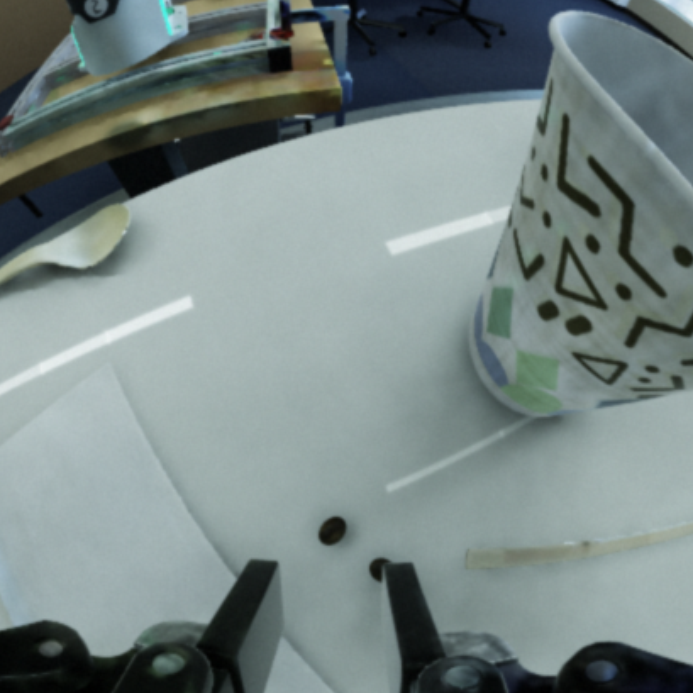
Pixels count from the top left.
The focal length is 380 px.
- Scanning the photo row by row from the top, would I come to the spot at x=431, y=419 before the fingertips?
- Yes.
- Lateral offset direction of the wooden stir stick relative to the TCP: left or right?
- Right.
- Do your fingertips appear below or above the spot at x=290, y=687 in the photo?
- Above.
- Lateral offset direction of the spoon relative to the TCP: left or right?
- Left.
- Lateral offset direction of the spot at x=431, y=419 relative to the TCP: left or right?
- Right.
